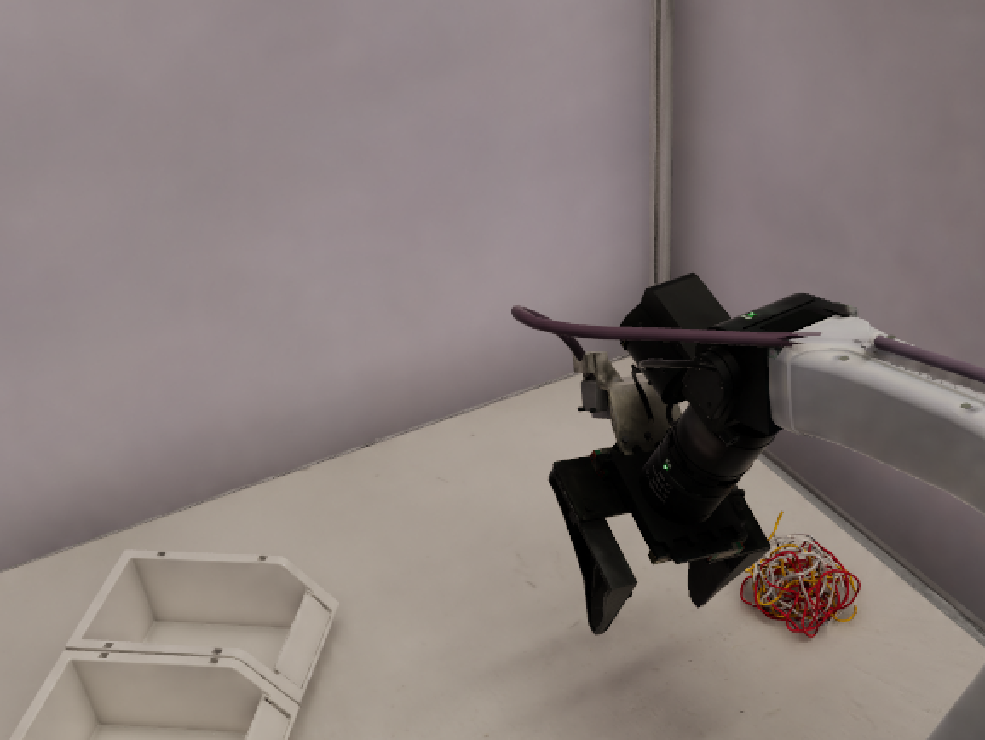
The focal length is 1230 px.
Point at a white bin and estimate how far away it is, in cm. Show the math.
Location: (271, 595)
Endpoints: (102, 585), (325, 638)
Size in pixels = √((325 − 102)² + (638 − 585)²) = 229 px
Physical size ≈ 18.8 cm
Depth = focal length × physical size / size in pixels = 1230 × 18.8 / 229 = 101.0 cm
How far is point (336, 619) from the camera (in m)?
1.109
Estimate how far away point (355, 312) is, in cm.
127.2
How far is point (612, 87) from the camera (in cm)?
129.0
